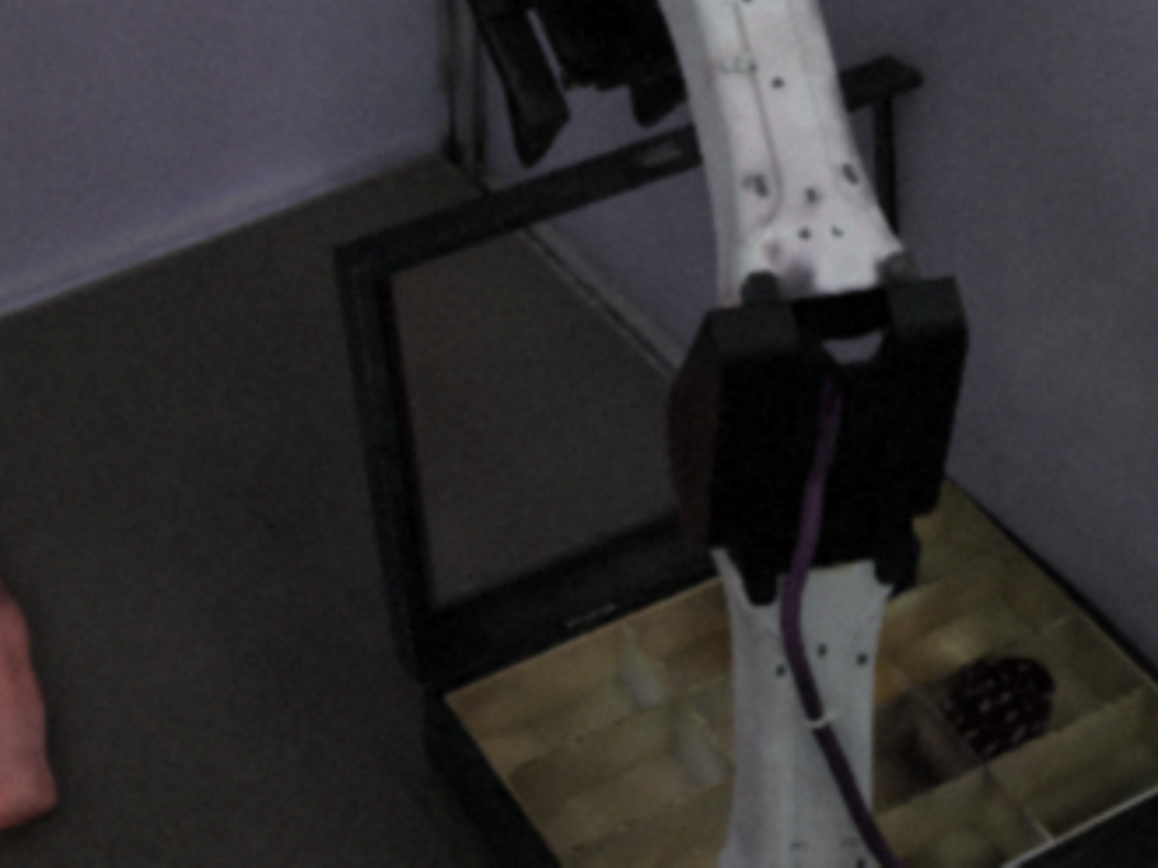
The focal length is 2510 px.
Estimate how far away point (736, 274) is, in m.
0.893
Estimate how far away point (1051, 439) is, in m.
1.320
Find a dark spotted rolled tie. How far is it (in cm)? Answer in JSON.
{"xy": [991, 729], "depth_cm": 126.6}
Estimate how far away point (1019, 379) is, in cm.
132.5
